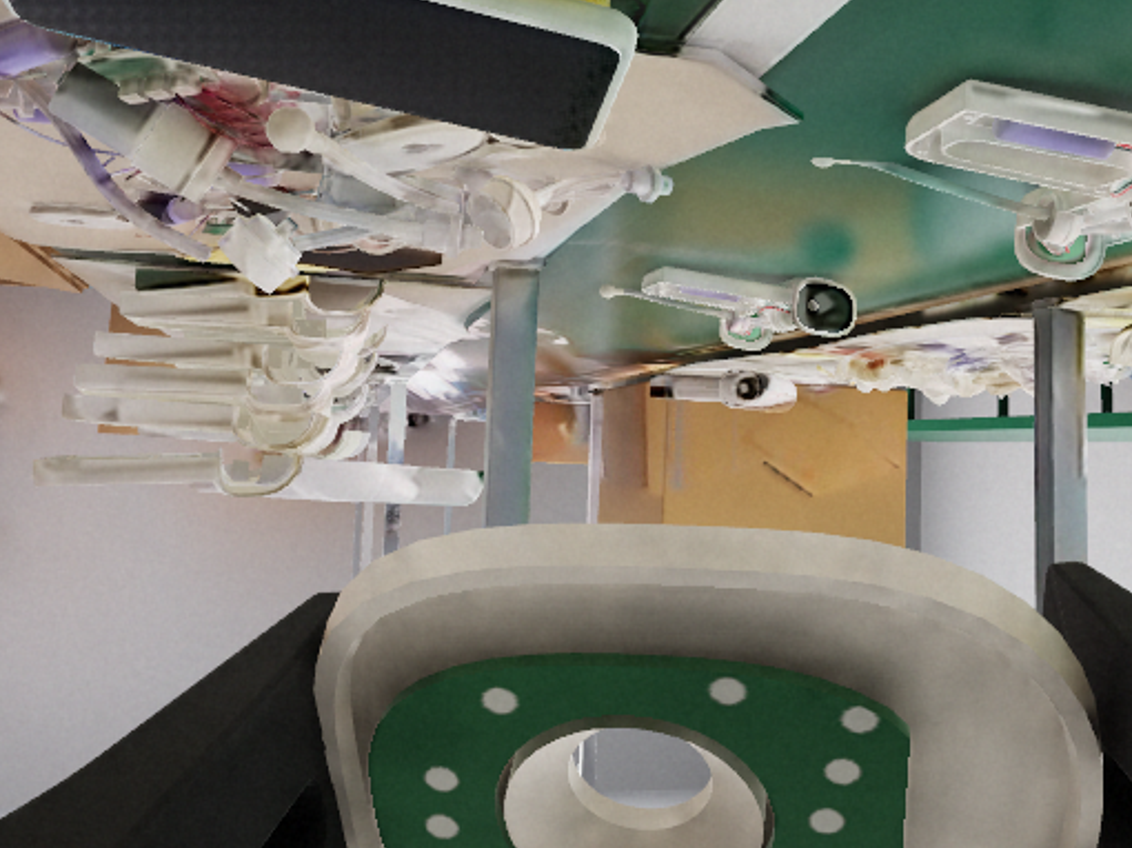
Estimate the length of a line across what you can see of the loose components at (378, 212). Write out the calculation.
Actual span ≈ 15.0 cm
Opposite edges: (113, 150), (523, 246)
Span in pixels = √((523 - 113)² + (246 - 150)²) = 421 px
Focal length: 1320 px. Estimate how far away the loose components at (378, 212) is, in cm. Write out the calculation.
Distance = focal length × actual span / span in pixels = 1320 × 15.0 / 421 = 47.0 cm
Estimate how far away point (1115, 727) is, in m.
0.091
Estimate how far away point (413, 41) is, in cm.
34.3
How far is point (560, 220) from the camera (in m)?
0.749
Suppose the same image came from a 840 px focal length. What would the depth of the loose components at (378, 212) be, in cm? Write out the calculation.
Distance = focal length × actual span / span in pixels = 840 × 15.0 / 421 = 29.9 cm
